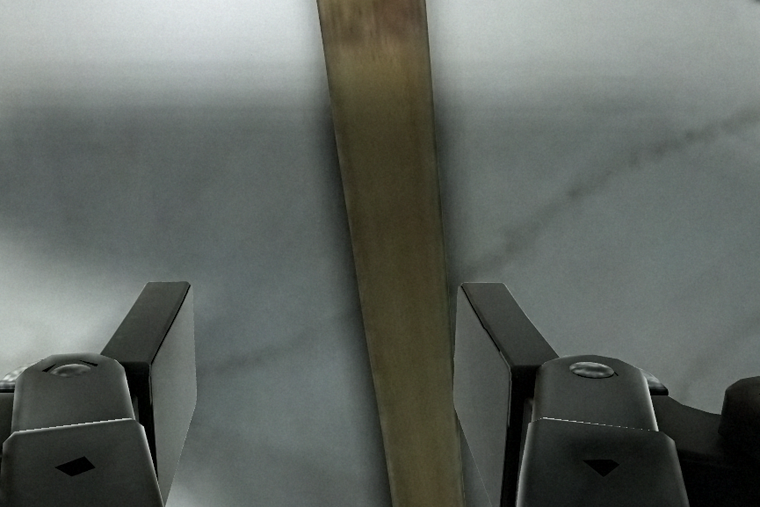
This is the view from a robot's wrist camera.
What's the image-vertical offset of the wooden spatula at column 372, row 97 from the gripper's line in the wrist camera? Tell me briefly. Shift 33 millimeters up to line up.
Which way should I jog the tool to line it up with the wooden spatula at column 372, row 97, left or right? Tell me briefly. Right for the wooden spatula at column 372, row 97.
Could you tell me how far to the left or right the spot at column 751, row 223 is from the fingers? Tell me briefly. 107 millimeters right.
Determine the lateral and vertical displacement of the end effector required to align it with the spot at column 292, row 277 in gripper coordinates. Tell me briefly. Move 7 millimeters left and 12 millimeters down.
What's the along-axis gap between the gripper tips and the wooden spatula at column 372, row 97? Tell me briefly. Around 66 millimeters to go.
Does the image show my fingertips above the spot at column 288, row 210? No.
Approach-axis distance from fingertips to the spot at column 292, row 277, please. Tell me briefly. That'd be 74 millimeters.
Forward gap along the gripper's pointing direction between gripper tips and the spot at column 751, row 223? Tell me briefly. Still 77 millimeters.
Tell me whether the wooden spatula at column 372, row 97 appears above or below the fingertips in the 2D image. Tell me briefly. The wooden spatula at column 372, row 97 appears above the fingertips in the 2D image.
